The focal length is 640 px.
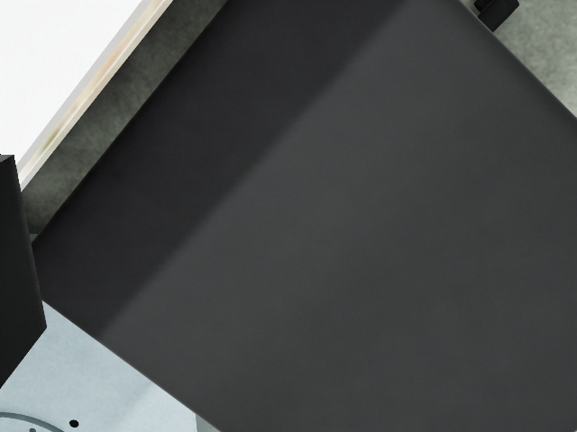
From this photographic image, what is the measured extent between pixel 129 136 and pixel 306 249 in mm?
159

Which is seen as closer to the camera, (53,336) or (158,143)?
(158,143)

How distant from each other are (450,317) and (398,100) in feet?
0.591

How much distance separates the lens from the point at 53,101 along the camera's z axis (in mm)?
278

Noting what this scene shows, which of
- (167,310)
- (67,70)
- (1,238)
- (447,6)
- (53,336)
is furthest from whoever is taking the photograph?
(53,336)

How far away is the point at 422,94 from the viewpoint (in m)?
0.447

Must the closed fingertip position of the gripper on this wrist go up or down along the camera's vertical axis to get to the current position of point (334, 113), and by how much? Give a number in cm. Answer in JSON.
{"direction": "up", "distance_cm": 7.7}

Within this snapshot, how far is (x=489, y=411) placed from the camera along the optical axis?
1.757 feet

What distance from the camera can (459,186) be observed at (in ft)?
1.540

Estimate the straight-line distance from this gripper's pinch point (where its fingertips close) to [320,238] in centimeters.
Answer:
39.6

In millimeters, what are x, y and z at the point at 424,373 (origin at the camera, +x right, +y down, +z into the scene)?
(112, 131, 526)

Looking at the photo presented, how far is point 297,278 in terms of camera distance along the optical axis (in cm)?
50.1

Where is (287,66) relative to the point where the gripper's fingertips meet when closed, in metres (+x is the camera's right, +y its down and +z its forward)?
(-0.007, -0.108, 0.352)

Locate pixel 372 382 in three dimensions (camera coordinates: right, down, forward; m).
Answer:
(0.070, 0.139, 0.531)

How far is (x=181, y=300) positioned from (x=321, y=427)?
0.548ft

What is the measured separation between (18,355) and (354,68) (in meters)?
0.384

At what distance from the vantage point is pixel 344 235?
1.597 feet

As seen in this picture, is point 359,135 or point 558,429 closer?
point 359,135

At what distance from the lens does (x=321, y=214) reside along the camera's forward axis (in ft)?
1.581

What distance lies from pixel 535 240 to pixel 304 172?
7.19 inches

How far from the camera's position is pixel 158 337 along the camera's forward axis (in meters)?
0.525

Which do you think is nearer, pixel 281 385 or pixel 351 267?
pixel 351 267

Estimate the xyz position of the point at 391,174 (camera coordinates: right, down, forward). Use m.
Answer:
(0.076, -0.031, 0.468)

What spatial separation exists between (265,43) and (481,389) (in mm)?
330

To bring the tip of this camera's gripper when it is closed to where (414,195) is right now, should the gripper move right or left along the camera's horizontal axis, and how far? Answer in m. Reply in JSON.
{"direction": "right", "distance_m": 0.087}

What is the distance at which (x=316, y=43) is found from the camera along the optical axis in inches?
17.28

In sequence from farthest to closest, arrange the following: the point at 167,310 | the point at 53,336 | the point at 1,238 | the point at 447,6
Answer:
the point at 53,336 > the point at 167,310 > the point at 447,6 > the point at 1,238
